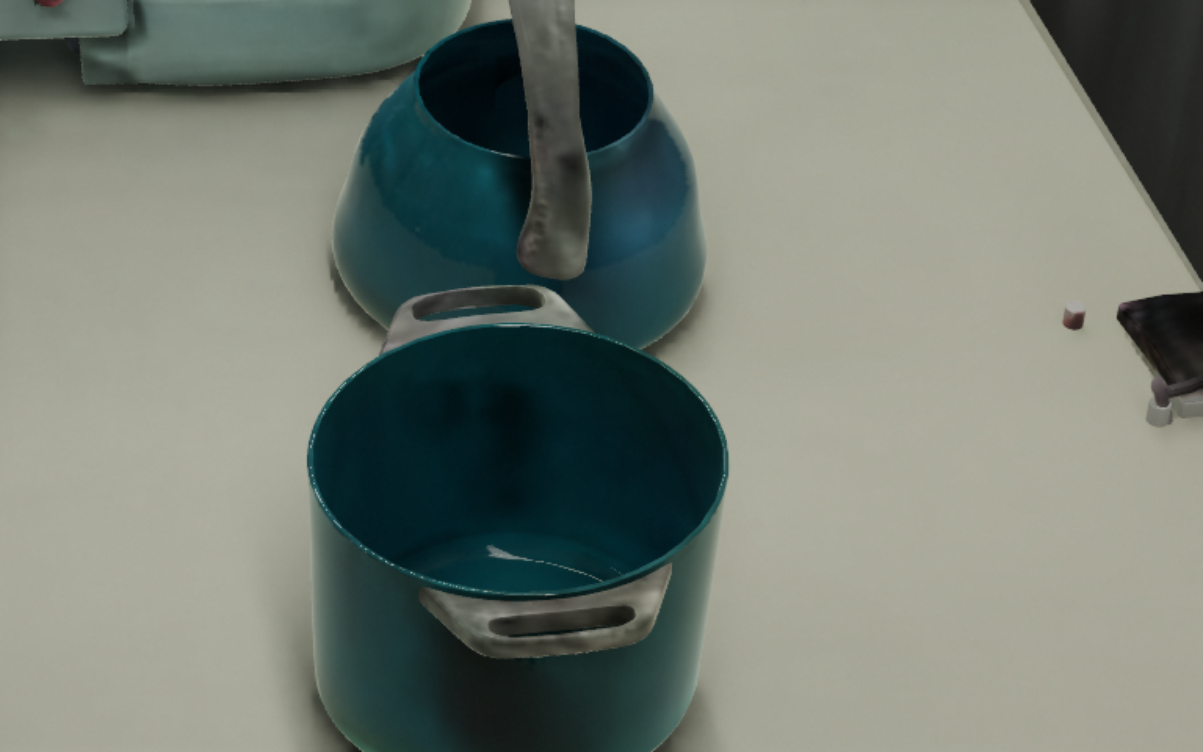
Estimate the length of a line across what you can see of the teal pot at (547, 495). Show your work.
True size ≈ 10.8 cm
Edges: (308, 518), (722, 518)
Size in the image = 722 − 308 = 414 px
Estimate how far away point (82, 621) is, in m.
0.85
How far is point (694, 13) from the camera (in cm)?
111.7
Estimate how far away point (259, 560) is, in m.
0.87
